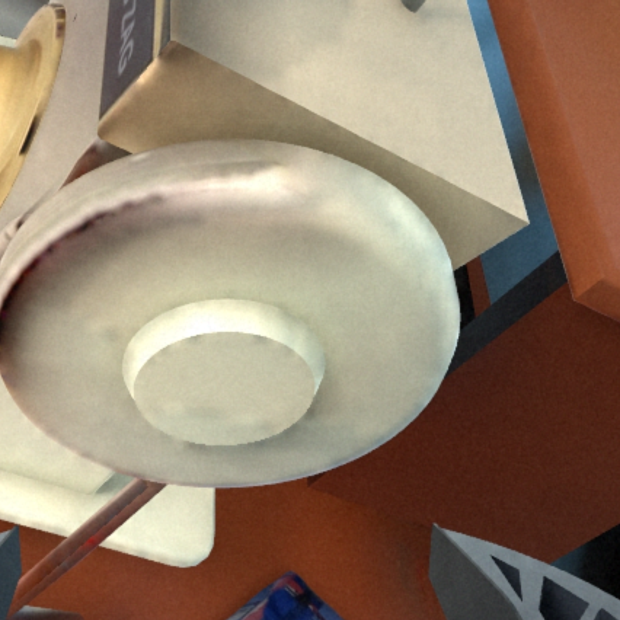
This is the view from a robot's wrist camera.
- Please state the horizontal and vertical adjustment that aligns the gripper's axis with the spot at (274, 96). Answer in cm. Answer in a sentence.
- Move the gripper 0.9 cm to the right and 7.6 cm up.
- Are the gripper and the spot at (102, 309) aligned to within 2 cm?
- No.
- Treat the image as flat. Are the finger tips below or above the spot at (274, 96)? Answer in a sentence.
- The finger tips appear below the spot at (274, 96) in the image.
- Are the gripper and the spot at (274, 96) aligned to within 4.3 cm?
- No.
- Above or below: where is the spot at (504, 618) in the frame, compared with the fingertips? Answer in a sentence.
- The spot at (504, 618) appears below the fingertips in the frame.
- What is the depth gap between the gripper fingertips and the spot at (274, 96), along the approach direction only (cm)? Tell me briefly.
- Looks like 2.2 cm.
